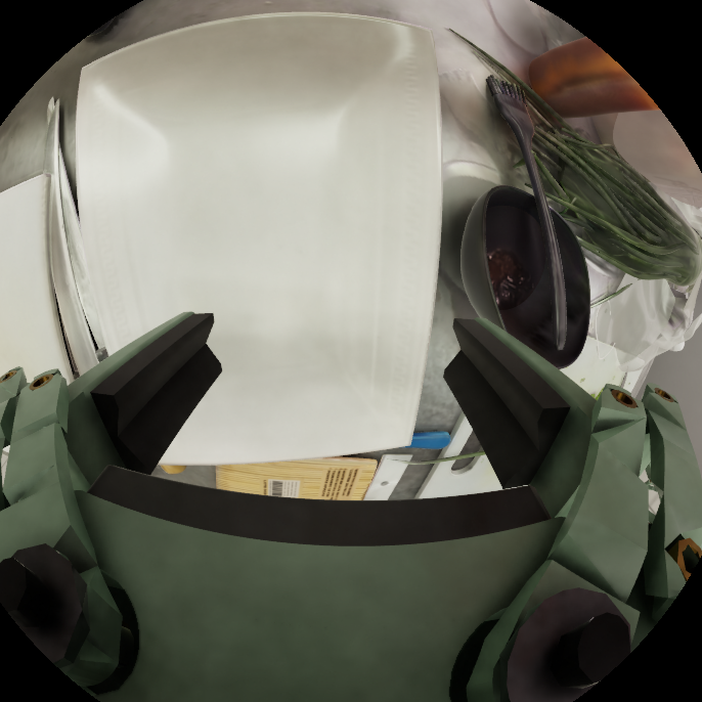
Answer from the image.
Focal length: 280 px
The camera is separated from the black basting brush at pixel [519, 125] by 0.13 m.
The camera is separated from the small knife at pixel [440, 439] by 0.25 m.
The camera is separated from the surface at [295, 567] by 0.02 m.
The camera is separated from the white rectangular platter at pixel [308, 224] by 0.15 m.
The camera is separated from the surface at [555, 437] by 0.04 m.
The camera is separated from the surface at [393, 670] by 0.01 m.
